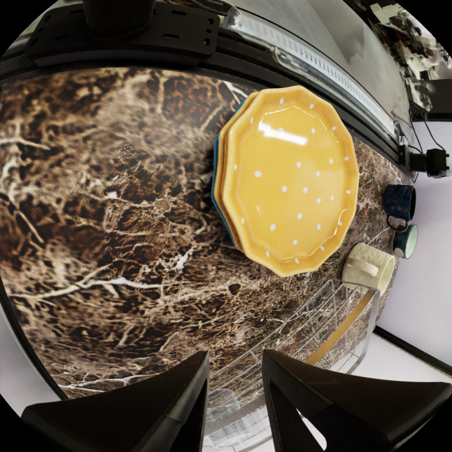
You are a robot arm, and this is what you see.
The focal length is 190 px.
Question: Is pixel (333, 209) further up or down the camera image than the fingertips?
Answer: up

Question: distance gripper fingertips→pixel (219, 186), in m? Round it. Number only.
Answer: 0.12

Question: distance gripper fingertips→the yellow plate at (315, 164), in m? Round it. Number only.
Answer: 0.20

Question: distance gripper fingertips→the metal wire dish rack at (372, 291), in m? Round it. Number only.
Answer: 0.23

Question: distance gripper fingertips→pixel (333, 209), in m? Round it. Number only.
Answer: 0.21

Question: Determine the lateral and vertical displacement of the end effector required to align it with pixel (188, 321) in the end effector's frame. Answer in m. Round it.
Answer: 0.05 to the left and 0.05 down

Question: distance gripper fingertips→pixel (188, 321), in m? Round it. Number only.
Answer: 0.15

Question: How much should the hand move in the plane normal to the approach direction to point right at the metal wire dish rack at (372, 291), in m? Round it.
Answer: 0.19 to the right and 0.02 down

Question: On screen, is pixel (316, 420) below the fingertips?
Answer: yes

